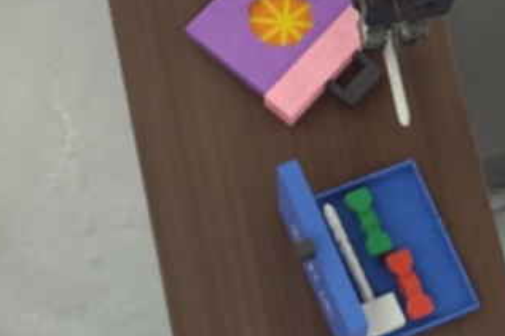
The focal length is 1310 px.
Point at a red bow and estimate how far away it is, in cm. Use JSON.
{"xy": [419, 300], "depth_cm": 127.7}
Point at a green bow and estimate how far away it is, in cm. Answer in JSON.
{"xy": [370, 228], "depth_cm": 128.8}
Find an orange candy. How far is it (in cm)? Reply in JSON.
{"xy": [281, 11], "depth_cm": 134.4}
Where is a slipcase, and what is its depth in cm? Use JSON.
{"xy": [246, 56], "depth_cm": 132.3}
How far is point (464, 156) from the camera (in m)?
1.34
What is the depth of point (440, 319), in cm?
128.3
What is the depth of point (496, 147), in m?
2.00
